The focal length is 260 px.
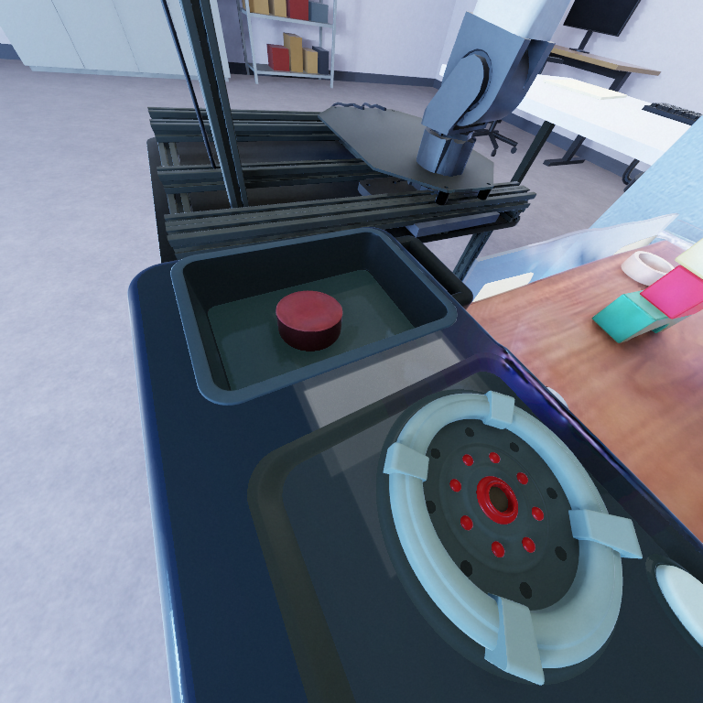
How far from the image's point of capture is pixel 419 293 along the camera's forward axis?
17.0 cm

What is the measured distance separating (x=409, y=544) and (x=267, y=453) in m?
0.057

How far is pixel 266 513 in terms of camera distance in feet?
0.282

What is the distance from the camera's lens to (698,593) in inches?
3.40

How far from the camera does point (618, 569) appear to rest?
8.5 centimetres

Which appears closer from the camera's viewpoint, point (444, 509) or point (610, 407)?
point (444, 509)

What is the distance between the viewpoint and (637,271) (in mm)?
276

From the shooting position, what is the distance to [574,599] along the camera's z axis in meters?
0.080

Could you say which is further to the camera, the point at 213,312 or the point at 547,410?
the point at 213,312

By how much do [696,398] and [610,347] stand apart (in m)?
0.063

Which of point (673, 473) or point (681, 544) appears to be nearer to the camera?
point (681, 544)

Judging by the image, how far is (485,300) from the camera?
0.756 ft

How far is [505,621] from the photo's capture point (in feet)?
0.236

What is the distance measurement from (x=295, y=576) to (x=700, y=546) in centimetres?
14.9

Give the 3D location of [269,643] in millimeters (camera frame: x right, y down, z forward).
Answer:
(-22, 79, 69)

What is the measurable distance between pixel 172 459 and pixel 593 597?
144 mm

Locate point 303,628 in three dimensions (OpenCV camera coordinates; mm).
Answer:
(-13, 77, 72)
